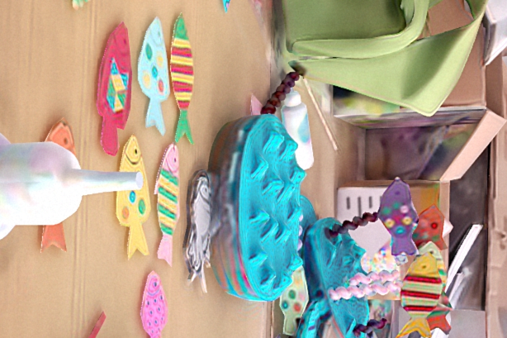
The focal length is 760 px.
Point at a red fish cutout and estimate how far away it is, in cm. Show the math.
Location: (114, 117)
Opposite edges: (110, 154), (119, 24)
Apparent size = √((119 - 110)² + (154 - 24)²) = 130 px
Physical size ≈ 7.3 cm
Depth = focal length · physical size / apparent size = 760 · 7.3 / 130 = 42.7 cm
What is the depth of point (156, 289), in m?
0.465
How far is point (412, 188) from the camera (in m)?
0.910
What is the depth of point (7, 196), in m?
0.176
